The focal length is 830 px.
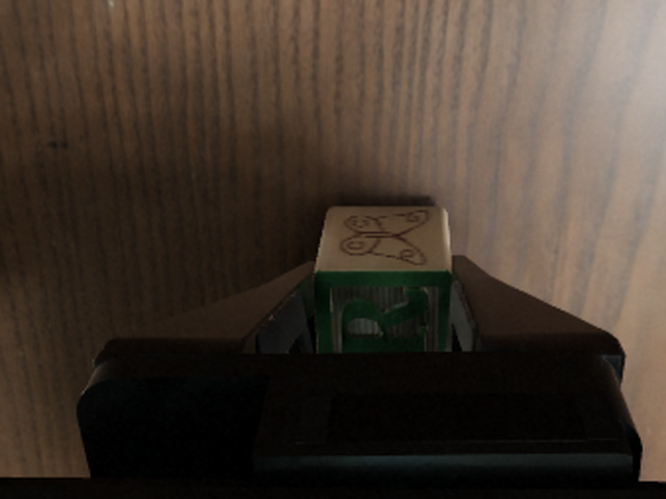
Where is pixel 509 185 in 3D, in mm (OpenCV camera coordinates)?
(42, -15, 194)

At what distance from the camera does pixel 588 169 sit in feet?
0.625

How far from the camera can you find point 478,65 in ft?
0.593

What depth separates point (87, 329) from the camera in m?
0.225

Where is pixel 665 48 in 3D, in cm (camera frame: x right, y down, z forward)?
(7.4, -4.5, 17.4)

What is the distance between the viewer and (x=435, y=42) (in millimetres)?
179

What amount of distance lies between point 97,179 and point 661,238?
0.137 m

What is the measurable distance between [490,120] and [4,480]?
0.123m

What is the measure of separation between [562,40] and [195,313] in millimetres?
99

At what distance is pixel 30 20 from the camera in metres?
0.186

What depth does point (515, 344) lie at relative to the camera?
114mm

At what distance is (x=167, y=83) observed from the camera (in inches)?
7.48

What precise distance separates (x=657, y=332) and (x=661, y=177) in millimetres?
44

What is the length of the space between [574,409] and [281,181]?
0.373 feet

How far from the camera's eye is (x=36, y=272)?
0.218 m

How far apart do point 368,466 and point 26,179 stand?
0.139 meters

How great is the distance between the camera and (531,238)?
0.201 m

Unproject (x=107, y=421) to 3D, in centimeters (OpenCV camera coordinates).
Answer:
(-2.9, 2.2, 11.5)
